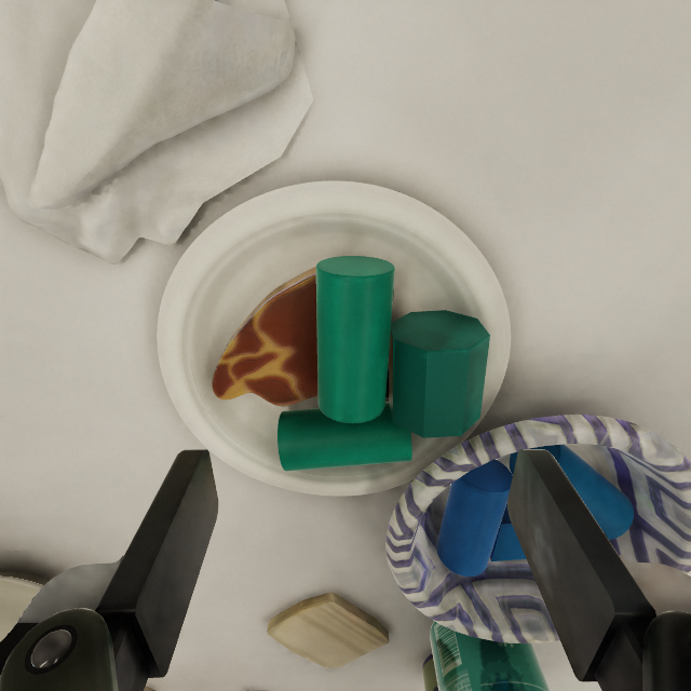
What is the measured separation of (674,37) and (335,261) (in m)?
0.138

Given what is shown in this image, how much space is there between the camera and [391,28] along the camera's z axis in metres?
0.137

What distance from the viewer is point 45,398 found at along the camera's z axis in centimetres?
20.5

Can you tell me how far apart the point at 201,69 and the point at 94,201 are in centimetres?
6.6

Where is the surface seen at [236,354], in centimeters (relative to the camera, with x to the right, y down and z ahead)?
(-4.7, 0.4, 17.5)

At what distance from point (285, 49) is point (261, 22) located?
0.019 m

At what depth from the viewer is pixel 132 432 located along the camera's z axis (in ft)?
0.703

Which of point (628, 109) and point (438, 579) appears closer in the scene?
point (628, 109)

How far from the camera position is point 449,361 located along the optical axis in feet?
0.483

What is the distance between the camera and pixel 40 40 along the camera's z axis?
0.420 feet

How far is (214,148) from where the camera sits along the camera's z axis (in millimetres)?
148

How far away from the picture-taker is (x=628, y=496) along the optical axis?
0.706ft

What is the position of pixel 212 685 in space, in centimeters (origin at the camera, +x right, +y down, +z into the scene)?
(-10.8, 27.6, 33.0)

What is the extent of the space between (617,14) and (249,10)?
0.122m

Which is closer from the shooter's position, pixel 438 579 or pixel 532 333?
pixel 532 333

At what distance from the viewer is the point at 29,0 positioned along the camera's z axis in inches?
4.90

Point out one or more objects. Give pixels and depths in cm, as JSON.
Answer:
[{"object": "light tan slab", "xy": [337, 621], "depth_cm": 27.7}, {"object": "green cylinder", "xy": [356, 326], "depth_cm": 14.0}, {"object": "green eight sided block", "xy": [428, 402], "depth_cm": 15.5}]

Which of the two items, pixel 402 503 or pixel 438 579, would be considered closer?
pixel 402 503
